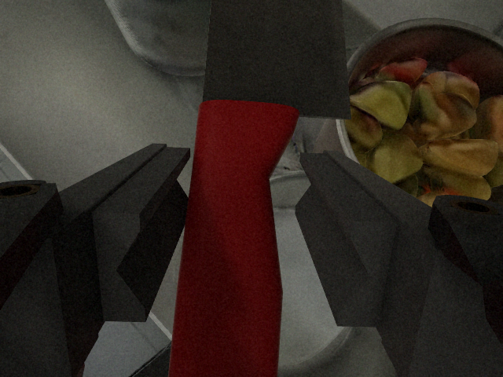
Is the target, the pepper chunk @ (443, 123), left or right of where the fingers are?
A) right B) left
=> A
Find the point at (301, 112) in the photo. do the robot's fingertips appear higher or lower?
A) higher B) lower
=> B
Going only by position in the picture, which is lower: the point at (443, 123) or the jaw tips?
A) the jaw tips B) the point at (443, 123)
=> A
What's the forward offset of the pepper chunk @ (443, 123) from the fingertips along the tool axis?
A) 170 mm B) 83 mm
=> B
